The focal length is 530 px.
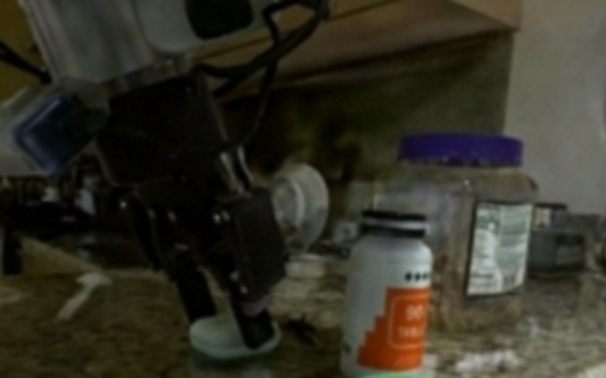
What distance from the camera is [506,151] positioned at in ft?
1.56

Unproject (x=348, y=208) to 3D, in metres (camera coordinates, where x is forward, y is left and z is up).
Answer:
(1.471, -0.122, -0.066)

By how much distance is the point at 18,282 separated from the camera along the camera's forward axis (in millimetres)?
526

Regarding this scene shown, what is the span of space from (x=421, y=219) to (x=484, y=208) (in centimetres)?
16.3

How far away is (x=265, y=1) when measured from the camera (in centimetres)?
26.9

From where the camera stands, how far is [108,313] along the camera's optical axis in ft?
1.42

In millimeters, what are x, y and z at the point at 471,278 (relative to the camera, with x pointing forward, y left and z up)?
(455, -142, -80)

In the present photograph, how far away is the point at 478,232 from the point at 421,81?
922 mm

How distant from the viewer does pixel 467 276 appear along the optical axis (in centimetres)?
45.2

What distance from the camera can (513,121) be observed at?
3.817ft

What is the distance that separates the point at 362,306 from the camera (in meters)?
0.31

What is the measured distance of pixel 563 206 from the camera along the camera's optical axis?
898mm
